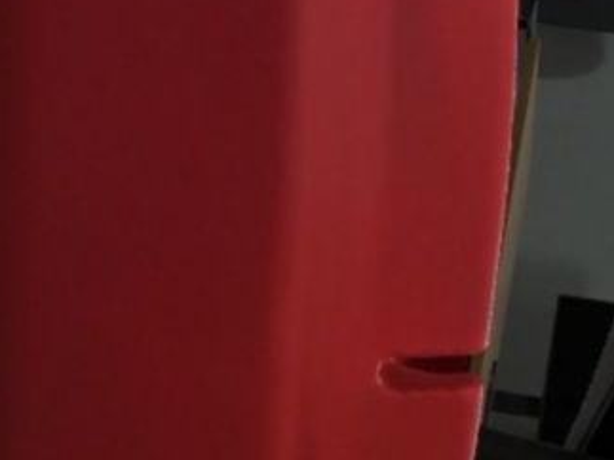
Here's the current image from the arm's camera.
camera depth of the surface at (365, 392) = 12.7 centimetres
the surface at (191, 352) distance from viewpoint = 12.0 centimetres
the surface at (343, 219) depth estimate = 12.1 centimetres
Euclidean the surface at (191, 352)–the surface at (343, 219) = 1.6 centimetres
